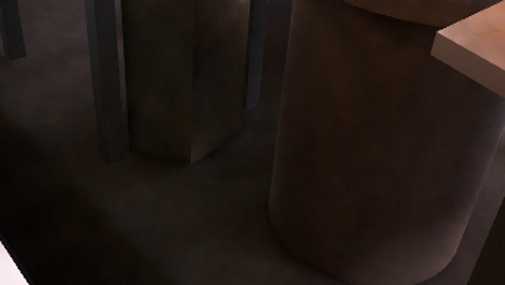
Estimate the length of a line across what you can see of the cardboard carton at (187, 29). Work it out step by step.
Real span ≈ 19.8 cm
Endpoints: (121, 24), (247, 34)
Span in pixels = sqrt((247 - 121)^2 + (34 - 24)^2) = 126 px
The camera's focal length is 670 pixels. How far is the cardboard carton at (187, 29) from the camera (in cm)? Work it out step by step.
Distance = focal length * real span / span in pixels = 670 * 19.8 / 126 = 105.3 cm
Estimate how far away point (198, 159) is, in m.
1.12
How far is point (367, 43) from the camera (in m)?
0.71
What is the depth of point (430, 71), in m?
0.71
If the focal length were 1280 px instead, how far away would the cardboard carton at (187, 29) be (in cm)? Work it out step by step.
Distance = focal length * real span / span in pixels = 1280 * 19.8 / 126 = 201.1 cm
